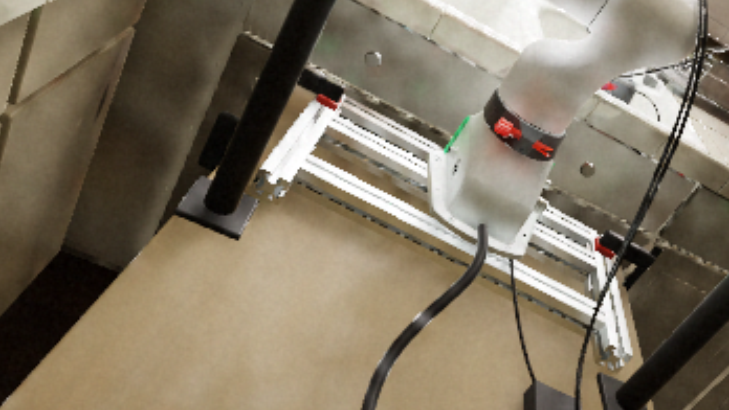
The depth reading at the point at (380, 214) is 0.8 m.
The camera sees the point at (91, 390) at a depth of 0.6 m.
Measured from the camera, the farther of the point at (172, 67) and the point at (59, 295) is the point at (59, 295).
